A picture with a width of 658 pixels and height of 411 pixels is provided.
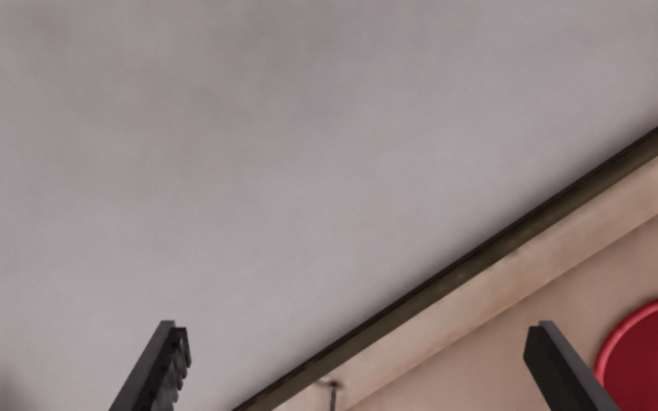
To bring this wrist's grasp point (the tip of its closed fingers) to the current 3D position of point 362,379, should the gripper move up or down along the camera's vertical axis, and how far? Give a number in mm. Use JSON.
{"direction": "down", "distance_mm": 50}

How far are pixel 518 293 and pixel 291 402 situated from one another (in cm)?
12.5

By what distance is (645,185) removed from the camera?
19.5cm

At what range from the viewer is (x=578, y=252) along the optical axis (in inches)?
8.09

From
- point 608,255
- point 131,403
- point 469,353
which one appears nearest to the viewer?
point 131,403

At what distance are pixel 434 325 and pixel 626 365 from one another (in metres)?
0.105

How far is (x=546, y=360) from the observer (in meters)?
0.115

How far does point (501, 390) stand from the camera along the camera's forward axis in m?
0.249

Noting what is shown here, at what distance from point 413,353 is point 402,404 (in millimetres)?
47

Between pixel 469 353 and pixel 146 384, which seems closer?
pixel 146 384

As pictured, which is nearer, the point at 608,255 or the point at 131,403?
the point at 131,403

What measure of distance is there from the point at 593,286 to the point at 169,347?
20.3 centimetres

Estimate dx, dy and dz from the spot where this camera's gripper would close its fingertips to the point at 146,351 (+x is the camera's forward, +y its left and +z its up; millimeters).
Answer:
(-13, 52, 1)

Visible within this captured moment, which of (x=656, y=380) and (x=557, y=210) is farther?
(x=656, y=380)

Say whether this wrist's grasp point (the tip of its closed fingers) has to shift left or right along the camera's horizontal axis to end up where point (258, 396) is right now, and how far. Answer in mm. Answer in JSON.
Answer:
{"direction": "left", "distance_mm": 47}

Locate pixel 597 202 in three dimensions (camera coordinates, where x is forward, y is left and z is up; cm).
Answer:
(19.9, -11.5, 0.1)

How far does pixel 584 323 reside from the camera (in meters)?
0.234

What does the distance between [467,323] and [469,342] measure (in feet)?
0.094

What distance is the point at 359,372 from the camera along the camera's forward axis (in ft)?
0.759

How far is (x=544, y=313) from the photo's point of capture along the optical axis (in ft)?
0.768

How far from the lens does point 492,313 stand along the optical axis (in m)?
0.217

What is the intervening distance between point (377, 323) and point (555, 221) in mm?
98

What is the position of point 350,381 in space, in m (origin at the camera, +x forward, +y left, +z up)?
(0.233, -0.011, -0.088)

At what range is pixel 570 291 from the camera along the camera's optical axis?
230 mm

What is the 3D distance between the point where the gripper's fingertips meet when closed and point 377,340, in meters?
0.104

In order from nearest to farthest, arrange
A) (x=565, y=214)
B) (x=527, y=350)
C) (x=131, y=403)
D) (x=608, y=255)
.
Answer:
(x=131, y=403)
(x=527, y=350)
(x=565, y=214)
(x=608, y=255)

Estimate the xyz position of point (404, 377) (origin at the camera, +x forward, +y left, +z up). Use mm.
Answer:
(251, -41, -93)
